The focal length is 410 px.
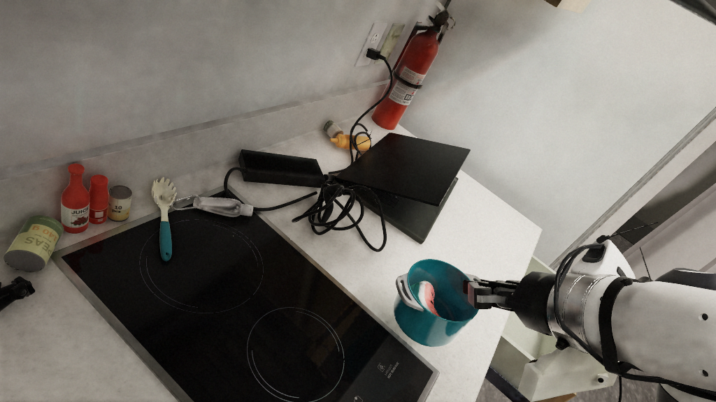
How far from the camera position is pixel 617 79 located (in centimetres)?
101.7

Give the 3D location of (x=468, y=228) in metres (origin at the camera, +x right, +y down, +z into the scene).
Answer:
(0.273, 0.069, 1.011)

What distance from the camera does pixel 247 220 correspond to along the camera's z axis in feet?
2.329

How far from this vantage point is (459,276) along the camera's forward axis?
0.642m

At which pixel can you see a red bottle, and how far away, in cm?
(74, 205), 52.9 cm

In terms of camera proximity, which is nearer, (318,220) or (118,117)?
(118,117)

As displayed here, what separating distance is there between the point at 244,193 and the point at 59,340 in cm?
37.0

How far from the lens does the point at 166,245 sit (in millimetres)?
592

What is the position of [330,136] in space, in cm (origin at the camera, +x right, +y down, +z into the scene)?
(-7.1, -16.5, 104.1)

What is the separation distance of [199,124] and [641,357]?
0.675 meters

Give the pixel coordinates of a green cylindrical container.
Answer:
(49, 232)

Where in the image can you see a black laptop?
(422, 179)

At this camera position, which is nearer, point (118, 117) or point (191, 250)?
point (118, 117)

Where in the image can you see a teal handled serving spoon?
[168, 190]

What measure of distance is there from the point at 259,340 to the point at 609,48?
41.11 inches

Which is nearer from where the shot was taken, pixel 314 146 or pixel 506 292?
pixel 506 292

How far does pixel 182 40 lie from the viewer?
22.00 inches

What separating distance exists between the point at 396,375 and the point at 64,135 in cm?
55.4

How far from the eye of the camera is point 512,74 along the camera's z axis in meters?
1.134

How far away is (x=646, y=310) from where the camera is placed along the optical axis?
14.24 inches

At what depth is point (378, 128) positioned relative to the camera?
1215 millimetres
